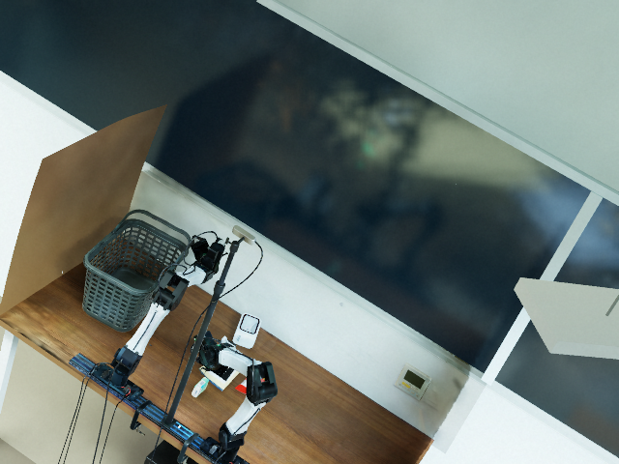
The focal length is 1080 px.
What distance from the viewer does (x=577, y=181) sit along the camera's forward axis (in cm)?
372.3

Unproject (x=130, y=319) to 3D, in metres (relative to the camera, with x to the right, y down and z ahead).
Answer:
(-0.702, 0.343, 4.208)

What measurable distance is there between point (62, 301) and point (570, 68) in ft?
7.08

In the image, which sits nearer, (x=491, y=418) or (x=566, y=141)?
(x=566, y=141)

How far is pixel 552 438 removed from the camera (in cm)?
412.9

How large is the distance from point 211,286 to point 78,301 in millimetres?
591

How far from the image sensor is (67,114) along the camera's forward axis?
4.70 metres

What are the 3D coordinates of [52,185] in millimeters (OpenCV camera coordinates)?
(-935, -171, 3914)

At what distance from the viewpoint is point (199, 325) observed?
447.6cm

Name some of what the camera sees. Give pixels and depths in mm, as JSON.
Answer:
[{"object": "grey plastic basket", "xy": [113, 302], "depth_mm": 4170}, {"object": "white barcode scanner", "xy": [242, 337], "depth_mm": 4434}]

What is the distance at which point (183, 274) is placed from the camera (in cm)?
399.4

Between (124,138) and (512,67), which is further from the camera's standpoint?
(124,138)

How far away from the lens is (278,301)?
450.3 cm

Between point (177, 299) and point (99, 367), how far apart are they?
0.40m

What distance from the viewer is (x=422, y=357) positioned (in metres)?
4.27

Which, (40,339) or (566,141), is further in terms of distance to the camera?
(40,339)

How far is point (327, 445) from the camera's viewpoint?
416.5 cm

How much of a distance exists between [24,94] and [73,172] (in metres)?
0.92
